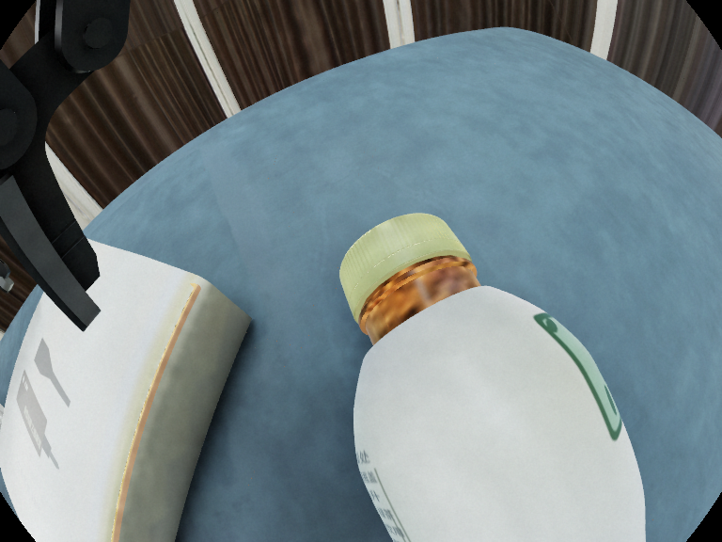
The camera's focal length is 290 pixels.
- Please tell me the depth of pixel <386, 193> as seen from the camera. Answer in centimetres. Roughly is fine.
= 16
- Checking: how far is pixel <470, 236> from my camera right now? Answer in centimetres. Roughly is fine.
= 14
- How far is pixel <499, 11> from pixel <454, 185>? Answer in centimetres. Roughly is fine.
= 57
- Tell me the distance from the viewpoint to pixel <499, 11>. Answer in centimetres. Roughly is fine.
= 37
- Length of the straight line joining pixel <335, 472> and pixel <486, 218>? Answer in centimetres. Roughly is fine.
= 14
